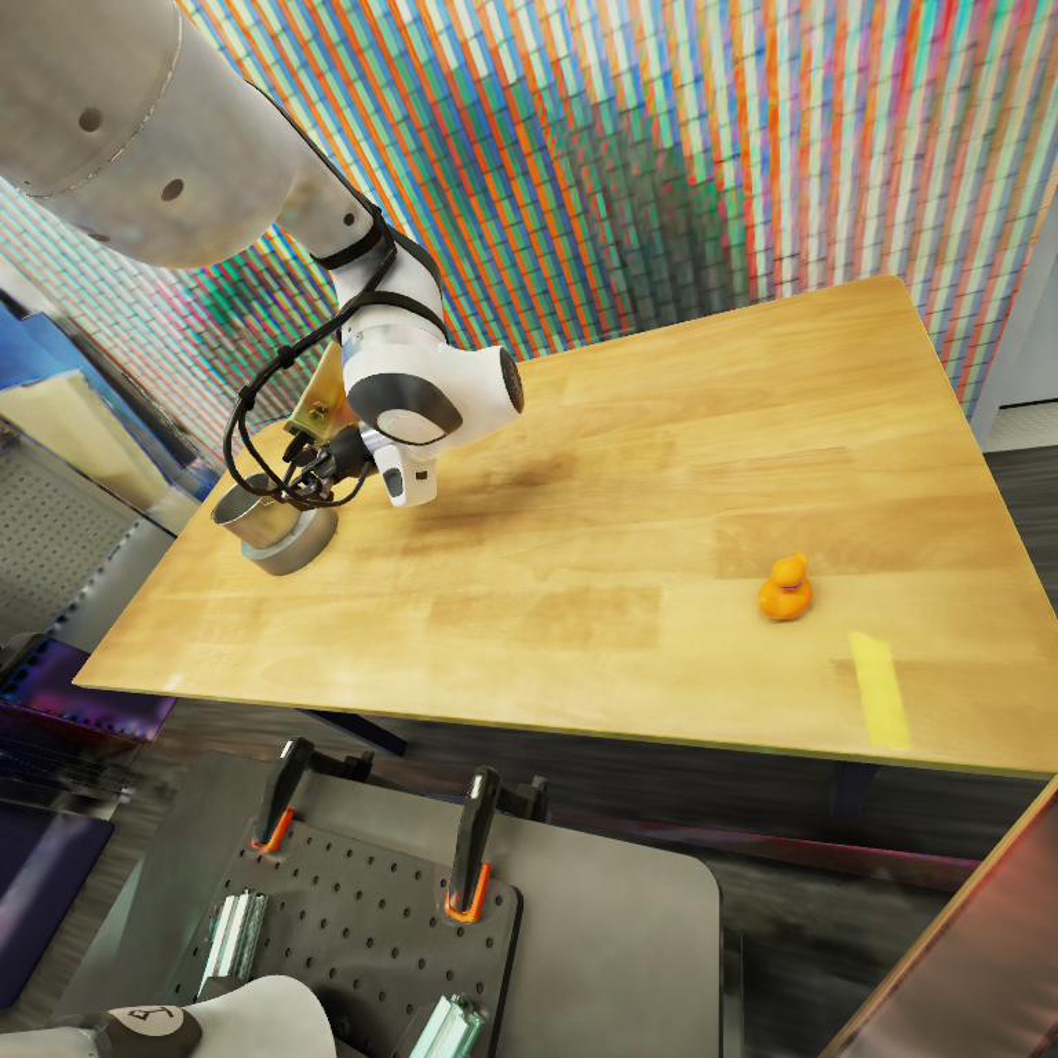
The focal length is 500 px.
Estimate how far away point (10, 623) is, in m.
1.523
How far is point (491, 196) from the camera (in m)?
0.879
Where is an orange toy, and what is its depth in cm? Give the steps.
Position in the image: (787, 594)
Edge pixels: (772, 617), (807, 558)
Size in pixels = √((807 − 772)² + (617 − 558)²) = 69 px
True size ≈ 5.6 cm
Depth = focal length × true size / size in pixels = 500 × 5.6 / 69 = 40.6 cm
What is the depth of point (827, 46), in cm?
66.1
